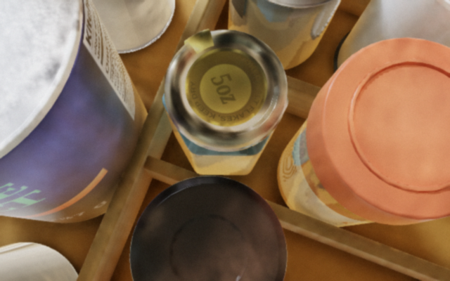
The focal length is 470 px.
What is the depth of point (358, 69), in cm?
13.9
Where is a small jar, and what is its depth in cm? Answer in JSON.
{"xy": [215, 88], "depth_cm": 17.5}
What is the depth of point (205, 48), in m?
0.18
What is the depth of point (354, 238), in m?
0.20
